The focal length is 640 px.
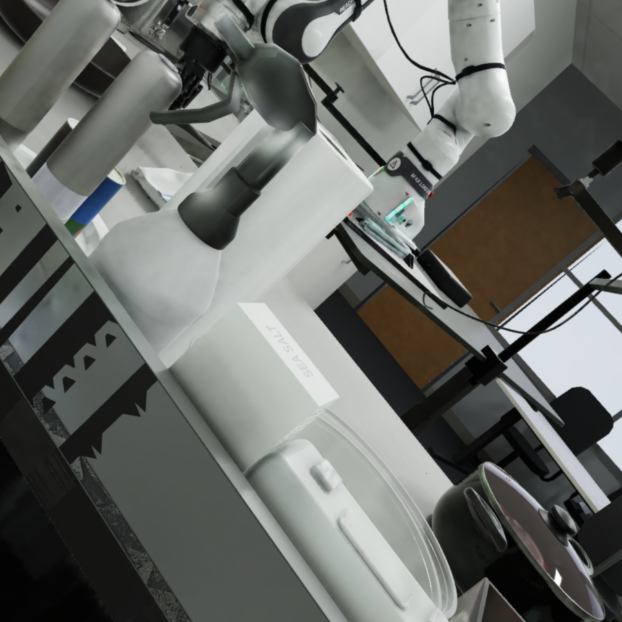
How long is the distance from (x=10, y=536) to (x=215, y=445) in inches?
14.97

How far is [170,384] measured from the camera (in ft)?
1.460

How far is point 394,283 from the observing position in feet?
4.413

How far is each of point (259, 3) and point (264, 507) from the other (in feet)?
3.146

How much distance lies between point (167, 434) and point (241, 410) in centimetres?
6.0

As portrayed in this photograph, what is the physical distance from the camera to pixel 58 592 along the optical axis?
0.652 metres

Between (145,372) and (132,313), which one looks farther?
(132,313)

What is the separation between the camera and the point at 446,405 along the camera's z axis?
7.355 ft

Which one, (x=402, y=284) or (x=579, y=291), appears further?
(x=579, y=291)

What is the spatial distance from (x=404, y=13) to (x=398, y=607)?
2.434m

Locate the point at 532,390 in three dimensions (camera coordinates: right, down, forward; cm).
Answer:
(70.1, 25.2, 201.3)

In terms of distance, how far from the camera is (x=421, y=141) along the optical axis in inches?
58.21

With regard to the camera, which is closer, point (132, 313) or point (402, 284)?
point (132, 313)

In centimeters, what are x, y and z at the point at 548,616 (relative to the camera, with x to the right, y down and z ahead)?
(29.5, 38.0, 78.8)

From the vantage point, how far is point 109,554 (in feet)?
1.472

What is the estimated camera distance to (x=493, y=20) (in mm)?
1357

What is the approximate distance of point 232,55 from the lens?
1079 millimetres
